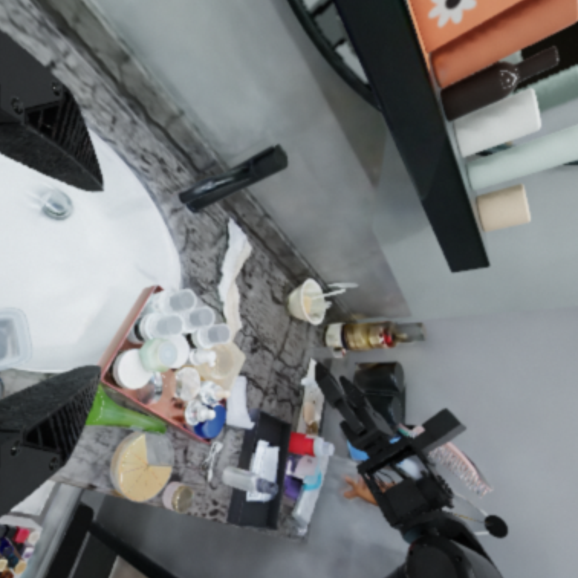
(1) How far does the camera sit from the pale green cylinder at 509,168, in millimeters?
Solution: 442 millimeters
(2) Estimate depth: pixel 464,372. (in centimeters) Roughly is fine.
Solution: 80 centimeters
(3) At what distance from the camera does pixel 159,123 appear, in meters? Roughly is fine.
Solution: 0.52 meters
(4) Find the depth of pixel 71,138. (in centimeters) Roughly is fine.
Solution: 12 centimeters
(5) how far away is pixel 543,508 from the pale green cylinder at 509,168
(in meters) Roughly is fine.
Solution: 0.55 meters
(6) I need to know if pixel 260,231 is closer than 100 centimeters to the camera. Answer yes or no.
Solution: yes
